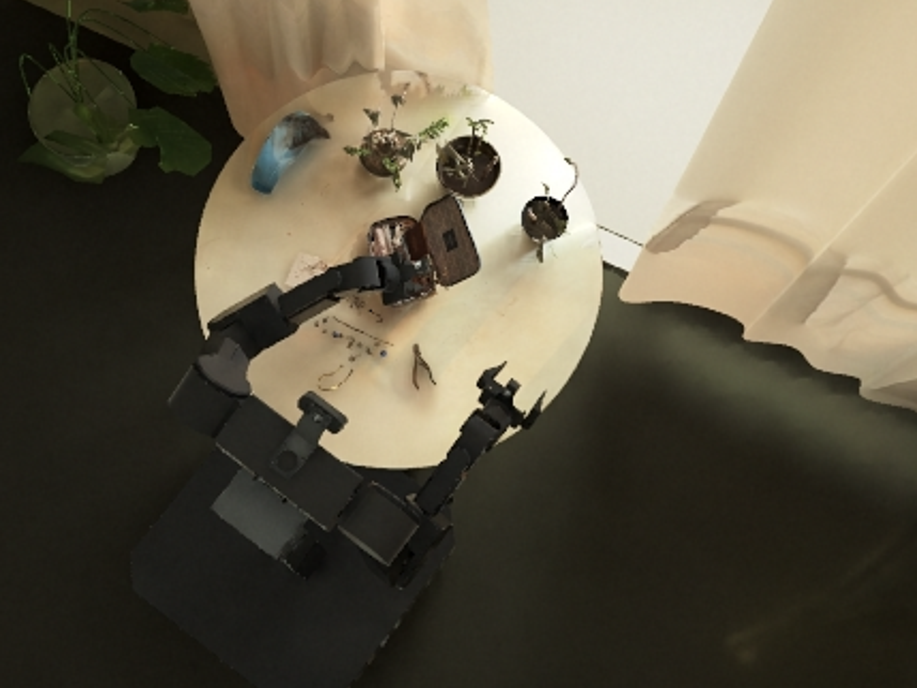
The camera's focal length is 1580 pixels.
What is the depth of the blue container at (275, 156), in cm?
365.7
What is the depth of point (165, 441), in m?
4.068
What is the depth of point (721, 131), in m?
2.804
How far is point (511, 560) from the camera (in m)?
4.045
